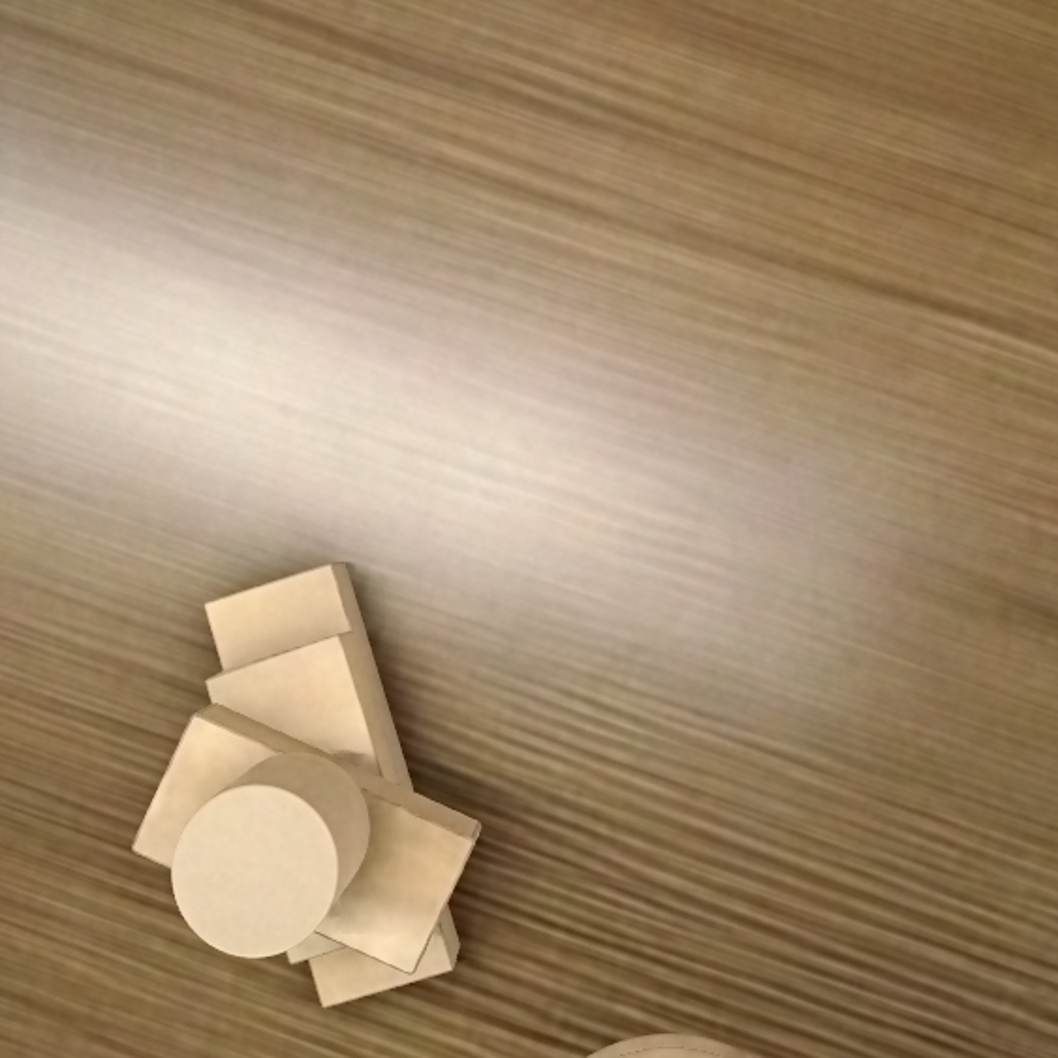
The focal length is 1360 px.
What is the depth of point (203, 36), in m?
0.32
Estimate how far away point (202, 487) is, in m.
0.31
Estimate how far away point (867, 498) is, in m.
0.31
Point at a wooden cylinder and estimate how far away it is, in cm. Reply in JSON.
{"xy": [243, 857], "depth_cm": 23.4}
